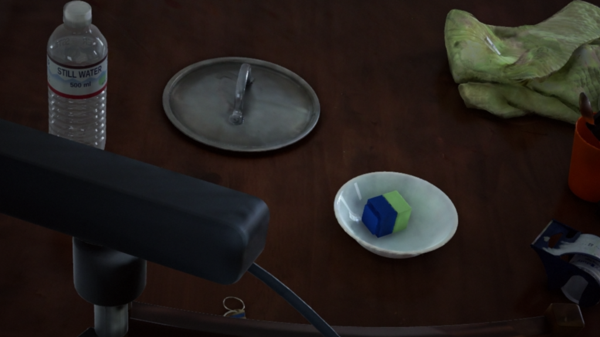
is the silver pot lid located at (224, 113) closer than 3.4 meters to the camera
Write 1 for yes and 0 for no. 1
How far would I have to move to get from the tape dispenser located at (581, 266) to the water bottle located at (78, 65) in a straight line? 0.57 meters
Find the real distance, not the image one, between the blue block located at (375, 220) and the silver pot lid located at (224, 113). 0.26 meters
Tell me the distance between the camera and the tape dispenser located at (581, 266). 1.39 meters
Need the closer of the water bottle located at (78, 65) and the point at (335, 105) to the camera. the water bottle located at (78, 65)
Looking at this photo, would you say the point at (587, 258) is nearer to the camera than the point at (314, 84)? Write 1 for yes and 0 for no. 1
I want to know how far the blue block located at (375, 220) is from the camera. 1.44 meters
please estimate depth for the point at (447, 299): 1.40 meters
